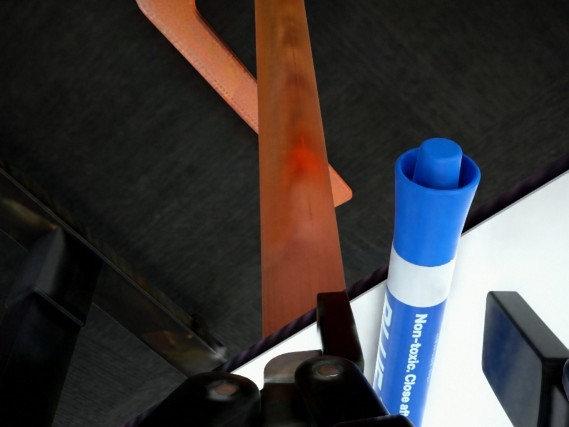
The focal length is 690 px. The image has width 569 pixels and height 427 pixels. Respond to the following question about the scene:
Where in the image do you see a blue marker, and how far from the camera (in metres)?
(412, 292), 0.169 metres

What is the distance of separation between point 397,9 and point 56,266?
50.3 centimetres

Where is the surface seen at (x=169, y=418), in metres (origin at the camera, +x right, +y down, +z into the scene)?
(-0.018, 0.032, 0.107)

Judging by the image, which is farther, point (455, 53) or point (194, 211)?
point (194, 211)

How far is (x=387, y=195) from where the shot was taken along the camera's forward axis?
37.58 inches

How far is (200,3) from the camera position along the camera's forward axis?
782 millimetres

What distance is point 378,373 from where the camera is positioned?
19.6cm

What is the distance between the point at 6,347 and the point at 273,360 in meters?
0.660

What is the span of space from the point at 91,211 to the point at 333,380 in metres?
0.893

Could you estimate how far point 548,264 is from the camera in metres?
0.185

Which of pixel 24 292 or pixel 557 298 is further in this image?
pixel 24 292

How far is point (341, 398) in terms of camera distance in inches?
4.42

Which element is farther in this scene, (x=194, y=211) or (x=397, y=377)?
(x=194, y=211)

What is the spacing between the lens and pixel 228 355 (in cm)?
104.2

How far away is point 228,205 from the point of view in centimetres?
96.2

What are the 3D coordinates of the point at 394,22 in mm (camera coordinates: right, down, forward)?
(129, -222, 799)

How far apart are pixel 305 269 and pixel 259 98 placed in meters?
0.144

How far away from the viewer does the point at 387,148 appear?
907 millimetres
